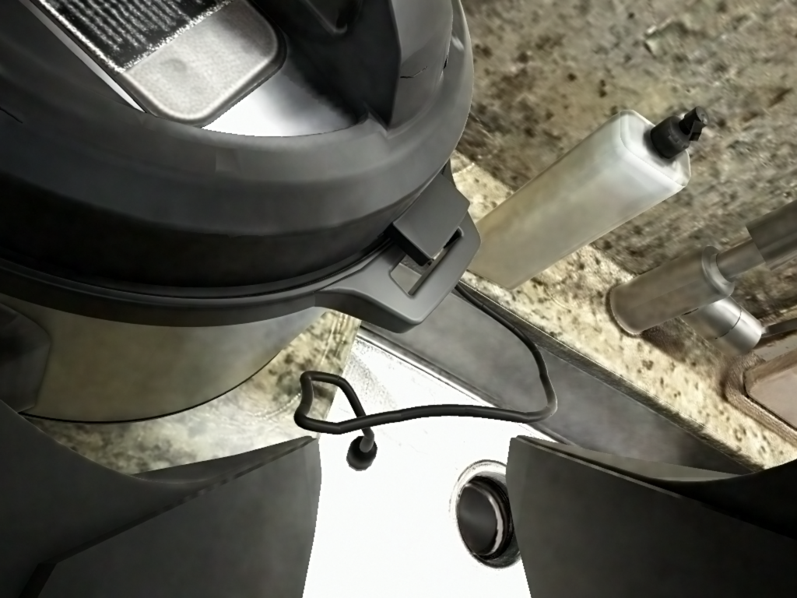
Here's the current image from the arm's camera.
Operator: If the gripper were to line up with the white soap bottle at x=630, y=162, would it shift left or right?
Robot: right
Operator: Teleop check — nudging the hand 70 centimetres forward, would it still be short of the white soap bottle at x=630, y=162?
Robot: no
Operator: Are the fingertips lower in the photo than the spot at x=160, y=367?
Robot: yes
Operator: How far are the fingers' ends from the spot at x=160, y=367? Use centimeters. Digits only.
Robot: 14.0
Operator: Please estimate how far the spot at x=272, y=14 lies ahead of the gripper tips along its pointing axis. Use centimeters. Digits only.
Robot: 11.0
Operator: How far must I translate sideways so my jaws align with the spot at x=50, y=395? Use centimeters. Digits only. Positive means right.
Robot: -14.4
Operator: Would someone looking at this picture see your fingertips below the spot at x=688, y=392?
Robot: yes
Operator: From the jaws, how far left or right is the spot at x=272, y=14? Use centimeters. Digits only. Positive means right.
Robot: -4.0
